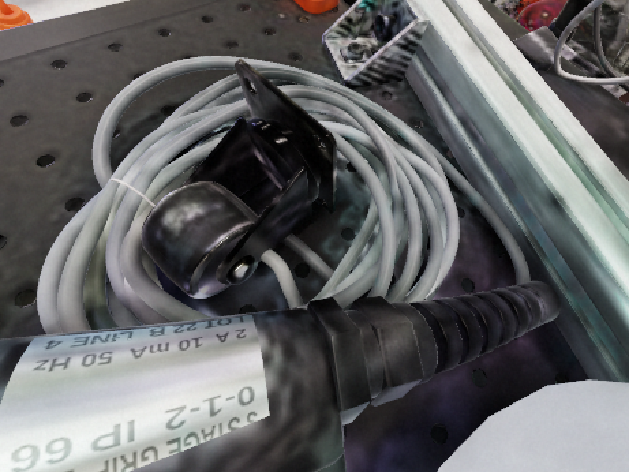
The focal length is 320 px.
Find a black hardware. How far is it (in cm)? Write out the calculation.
Position in the image: (193, 223)
Endpoints: (193, 297), (301, 107)
Size in pixels = √((301 − 193)² + (297 − 107)²) = 219 px
Real size ≈ 6.6 cm
Depth = focal length × real size / size in pixels = 320 × 6.6 / 219 = 9.6 cm
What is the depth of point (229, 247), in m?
0.10
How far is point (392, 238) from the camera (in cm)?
11.4
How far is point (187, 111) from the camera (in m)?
0.12
